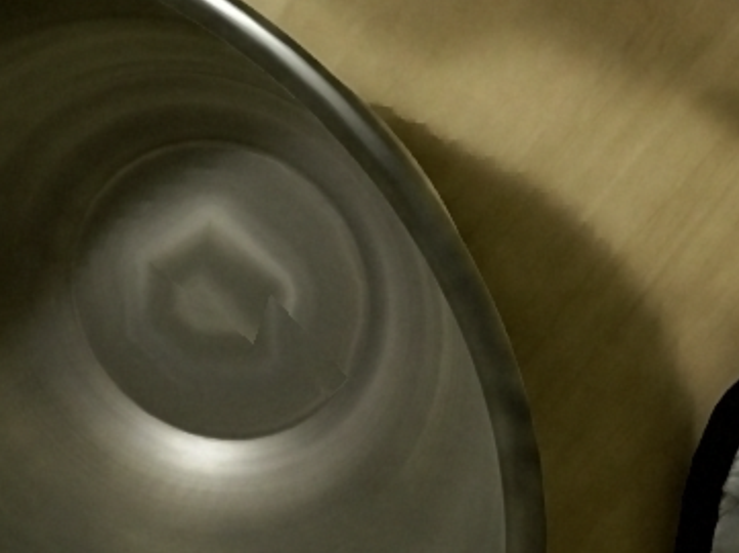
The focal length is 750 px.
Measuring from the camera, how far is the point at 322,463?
257mm

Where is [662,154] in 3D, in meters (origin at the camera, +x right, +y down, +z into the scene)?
(0.087, -0.036, 0.210)

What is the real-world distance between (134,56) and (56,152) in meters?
0.049

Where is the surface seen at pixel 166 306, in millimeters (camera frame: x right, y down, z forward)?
(-65, 8, 263)

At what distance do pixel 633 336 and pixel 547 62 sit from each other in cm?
8.9

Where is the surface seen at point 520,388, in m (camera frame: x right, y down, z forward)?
(0.024, 0.017, 0.119)

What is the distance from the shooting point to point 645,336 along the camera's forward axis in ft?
0.751

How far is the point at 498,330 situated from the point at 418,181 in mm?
26

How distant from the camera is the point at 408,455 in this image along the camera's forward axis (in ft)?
0.762

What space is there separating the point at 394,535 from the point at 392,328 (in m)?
0.058

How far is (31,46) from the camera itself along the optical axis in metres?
0.205

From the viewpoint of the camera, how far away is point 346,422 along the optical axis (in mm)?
255

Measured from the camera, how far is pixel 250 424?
0.883ft

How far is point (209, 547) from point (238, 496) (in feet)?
0.053

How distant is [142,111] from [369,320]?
0.095m

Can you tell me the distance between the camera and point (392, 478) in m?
0.236

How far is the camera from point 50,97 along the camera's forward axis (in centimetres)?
22.6

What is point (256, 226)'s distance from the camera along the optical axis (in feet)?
0.810
